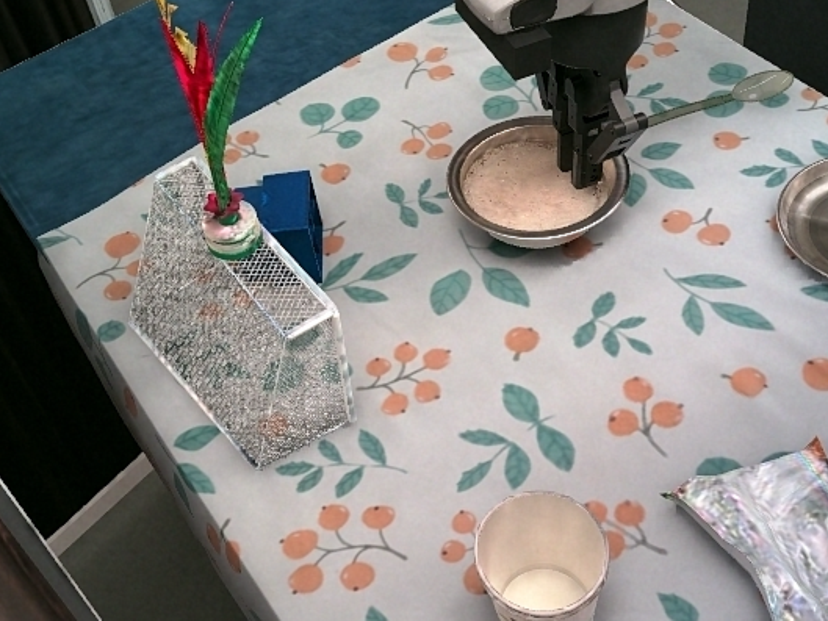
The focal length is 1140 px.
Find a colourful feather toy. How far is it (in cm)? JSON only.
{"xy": [223, 230], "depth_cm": 73.9}
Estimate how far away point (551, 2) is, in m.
0.703
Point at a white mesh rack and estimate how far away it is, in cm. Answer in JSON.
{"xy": [306, 326], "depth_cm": 69.8}
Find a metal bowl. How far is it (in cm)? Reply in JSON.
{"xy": [525, 238], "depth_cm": 82.0}
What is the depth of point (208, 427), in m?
0.808
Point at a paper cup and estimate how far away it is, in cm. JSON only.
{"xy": [547, 534], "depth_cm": 65.7}
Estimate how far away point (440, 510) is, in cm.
73.4
